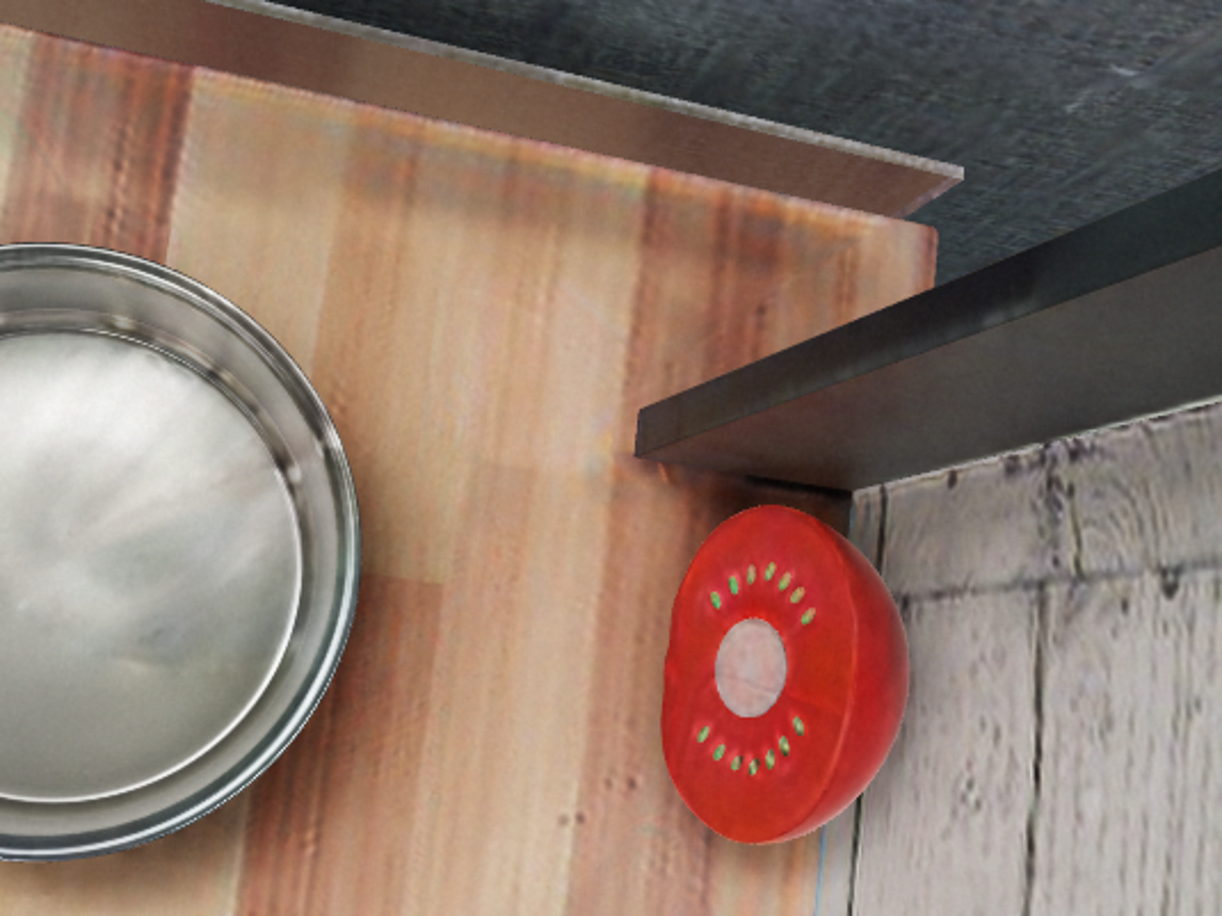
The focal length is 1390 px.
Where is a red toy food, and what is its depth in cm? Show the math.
Pixel: (766, 633)
Endpoints: (777, 842), (794, 509)
Size in pixels = √((794 - 777)² + (842 - 509)²) = 333 px
Physical size ≈ 5.8 cm
Depth = focal length · physical size / size in pixels = 1390 · 5.8 / 333 = 24.2 cm
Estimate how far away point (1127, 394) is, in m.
0.188
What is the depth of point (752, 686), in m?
0.247
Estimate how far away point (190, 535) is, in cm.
25.5
